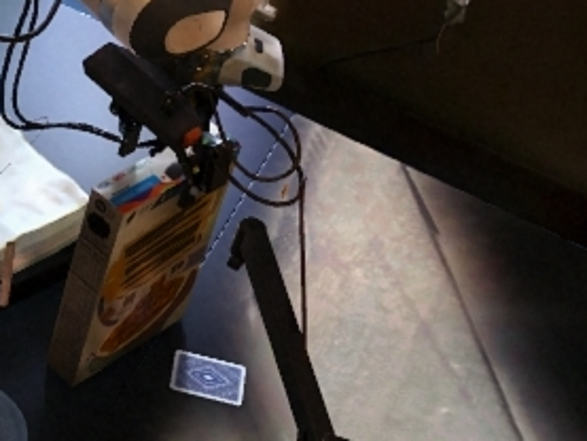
Prompt: Which is further into the scene, the spot at <535, 253> or the playing card seen at <215, 374>?
Response: The spot at <535, 253> is further.

Prompt: Estimate the real-world distance between the spot at <535, 253> and the playing card seen at <215, 374>. No need to be exact.
Response: Around 0.6 m, point to point.

Prompt: Compared with the spot at <5, 316>, is the spot at <422, 15> farther from the camera?
Response: Yes

Prompt: closer to camera: the spot at <109, 372> or the spot at <492, 107>?
Response: The spot at <109, 372> is in front.

Prompt: Give me the range from the camera to the spot at <210, 386>. No need to be exact.
Response: That's 1.9 m.

Prompt: From the camera, how far is the spot at <473, 355>? No need to be exact.
Response: Roughly 2.0 m.

